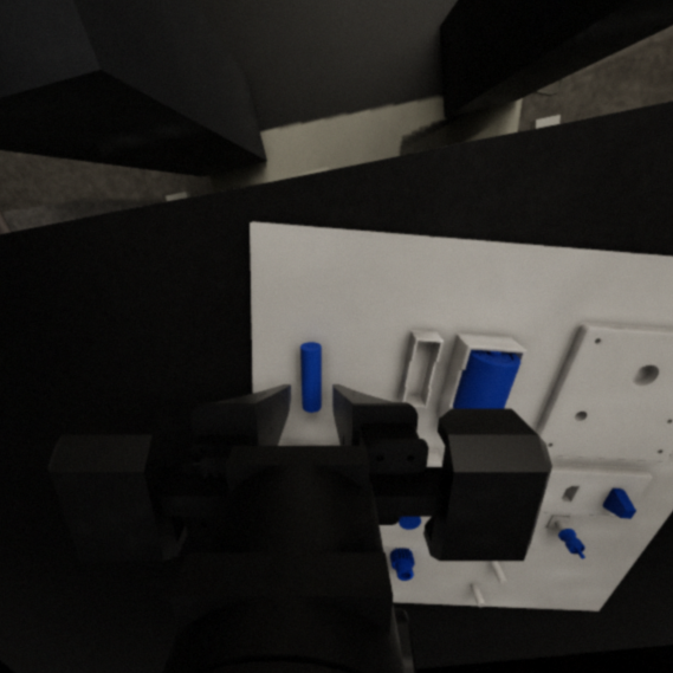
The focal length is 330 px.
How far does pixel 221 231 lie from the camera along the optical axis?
0.668 ft

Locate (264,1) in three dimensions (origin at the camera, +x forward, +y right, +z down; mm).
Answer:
(576, -127, -584)

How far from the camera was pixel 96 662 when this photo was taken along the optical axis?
0.408 metres

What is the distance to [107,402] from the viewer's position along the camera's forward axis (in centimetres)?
25.1

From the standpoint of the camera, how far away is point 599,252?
211mm

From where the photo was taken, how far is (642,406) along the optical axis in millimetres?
250

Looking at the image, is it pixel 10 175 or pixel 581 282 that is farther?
pixel 10 175

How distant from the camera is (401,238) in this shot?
20.3 cm

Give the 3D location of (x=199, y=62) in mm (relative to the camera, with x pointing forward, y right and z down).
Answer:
(344, -145, -289)

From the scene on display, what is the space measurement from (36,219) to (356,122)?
1009mm

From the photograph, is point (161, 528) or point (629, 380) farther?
point (629, 380)

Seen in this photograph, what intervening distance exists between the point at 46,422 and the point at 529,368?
0.379 meters

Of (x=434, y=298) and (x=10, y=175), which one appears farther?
(x=10, y=175)

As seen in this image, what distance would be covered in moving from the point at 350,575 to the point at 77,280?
24.2 centimetres

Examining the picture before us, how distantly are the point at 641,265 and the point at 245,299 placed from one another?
0.257 meters

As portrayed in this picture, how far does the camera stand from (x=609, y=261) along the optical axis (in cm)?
21.4

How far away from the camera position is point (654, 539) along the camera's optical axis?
13.19 inches
